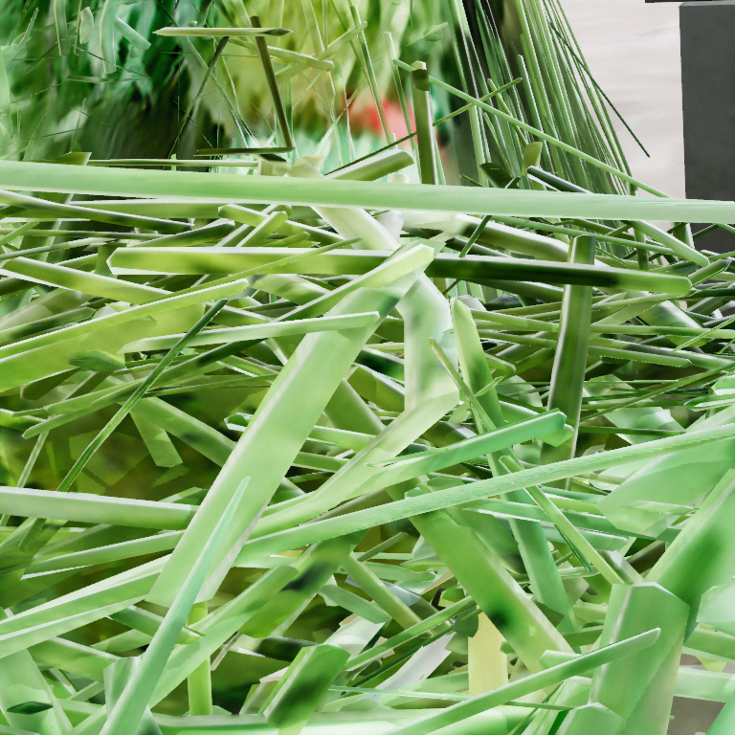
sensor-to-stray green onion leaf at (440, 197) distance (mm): 178
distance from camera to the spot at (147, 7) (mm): 907
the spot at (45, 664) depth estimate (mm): 217
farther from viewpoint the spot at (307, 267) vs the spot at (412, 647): spot at (412, 647)
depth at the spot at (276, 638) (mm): 293
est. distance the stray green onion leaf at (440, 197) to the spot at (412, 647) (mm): 173
